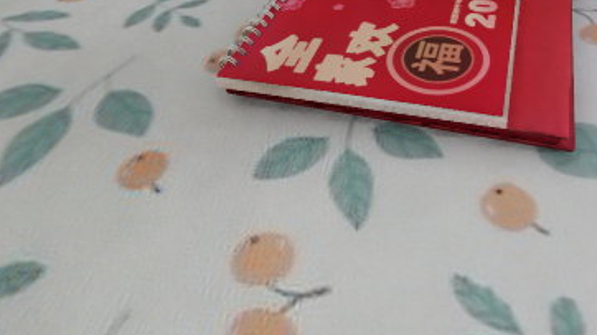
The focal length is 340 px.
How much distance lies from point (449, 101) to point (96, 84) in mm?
198

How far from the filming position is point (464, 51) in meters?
0.150

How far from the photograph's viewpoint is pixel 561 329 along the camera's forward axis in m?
0.090

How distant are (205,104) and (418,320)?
15.2 cm

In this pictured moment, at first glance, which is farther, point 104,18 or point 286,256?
point 104,18

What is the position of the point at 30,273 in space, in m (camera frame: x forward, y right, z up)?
(0.163, -0.099, -0.042)

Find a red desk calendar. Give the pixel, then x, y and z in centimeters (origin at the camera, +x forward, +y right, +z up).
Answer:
[434,48], at (15.6, 6.9, 5.8)

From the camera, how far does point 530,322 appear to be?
0.308 feet

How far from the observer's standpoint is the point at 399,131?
0.501ft

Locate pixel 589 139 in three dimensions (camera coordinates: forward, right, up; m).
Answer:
(0.121, 0.129, 0.013)

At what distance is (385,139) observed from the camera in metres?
0.152

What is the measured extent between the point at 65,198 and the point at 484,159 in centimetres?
18.7

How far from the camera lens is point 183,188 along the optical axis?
16.8 centimetres

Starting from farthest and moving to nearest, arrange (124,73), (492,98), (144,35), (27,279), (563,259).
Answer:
1. (144,35)
2. (124,73)
3. (27,279)
4. (492,98)
5. (563,259)

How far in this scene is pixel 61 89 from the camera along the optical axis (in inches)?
9.25

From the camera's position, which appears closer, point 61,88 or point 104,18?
point 61,88

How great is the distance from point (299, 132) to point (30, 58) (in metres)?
0.190

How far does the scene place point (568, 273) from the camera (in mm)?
97
